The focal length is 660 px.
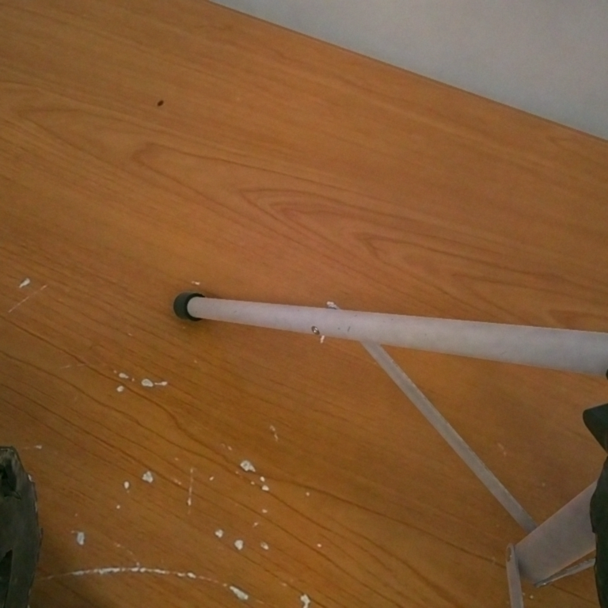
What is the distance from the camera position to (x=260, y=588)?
349 millimetres

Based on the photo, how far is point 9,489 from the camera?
96 mm

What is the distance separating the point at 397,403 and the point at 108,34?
426mm

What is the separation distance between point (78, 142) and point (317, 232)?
205mm

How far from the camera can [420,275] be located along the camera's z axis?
1.532ft

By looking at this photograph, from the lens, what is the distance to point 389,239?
483 mm

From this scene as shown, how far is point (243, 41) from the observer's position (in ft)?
1.98

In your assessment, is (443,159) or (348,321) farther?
(443,159)

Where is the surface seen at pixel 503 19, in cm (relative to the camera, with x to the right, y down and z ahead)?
(16.1, -22.9, 53.6)

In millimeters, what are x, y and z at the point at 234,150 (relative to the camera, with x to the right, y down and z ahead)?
(-55, -121, 525)

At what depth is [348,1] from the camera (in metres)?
0.59

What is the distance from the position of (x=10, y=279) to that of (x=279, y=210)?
0.19 meters

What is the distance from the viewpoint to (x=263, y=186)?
50.6 cm

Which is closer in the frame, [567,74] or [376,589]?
[376,589]

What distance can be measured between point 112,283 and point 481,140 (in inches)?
12.42

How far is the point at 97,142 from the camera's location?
52.3cm

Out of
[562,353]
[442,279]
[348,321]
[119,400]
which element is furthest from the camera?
[442,279]

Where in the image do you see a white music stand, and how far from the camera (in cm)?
(487, 340), 22.2 cm
